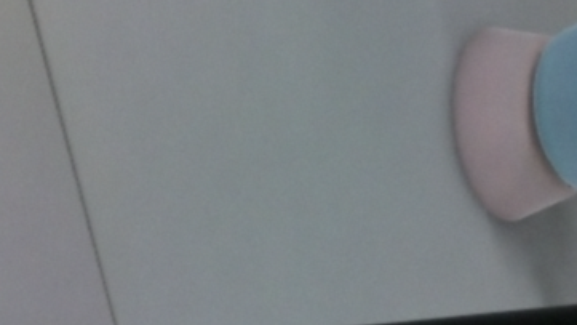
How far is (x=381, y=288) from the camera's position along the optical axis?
1953 millimetres

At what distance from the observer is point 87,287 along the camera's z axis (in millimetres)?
1719

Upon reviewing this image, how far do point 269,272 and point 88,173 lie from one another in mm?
167

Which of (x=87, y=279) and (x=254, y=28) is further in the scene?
(x=254, y=28)

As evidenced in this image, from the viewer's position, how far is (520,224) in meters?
2.10

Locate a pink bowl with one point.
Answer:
[507, 116]

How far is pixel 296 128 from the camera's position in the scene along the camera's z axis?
6.223ft

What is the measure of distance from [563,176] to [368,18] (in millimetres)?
161

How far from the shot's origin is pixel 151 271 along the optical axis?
5.792 ft

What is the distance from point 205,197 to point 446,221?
0.25 metres

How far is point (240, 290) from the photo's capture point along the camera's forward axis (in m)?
1.83

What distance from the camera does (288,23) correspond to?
190.2cm

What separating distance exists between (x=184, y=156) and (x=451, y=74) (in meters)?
0.29

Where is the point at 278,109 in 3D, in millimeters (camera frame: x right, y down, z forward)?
(-5, -29, 1884)

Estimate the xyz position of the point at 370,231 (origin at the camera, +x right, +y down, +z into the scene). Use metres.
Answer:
(0.047, 0.039, 1.950)

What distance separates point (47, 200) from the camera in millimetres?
1699
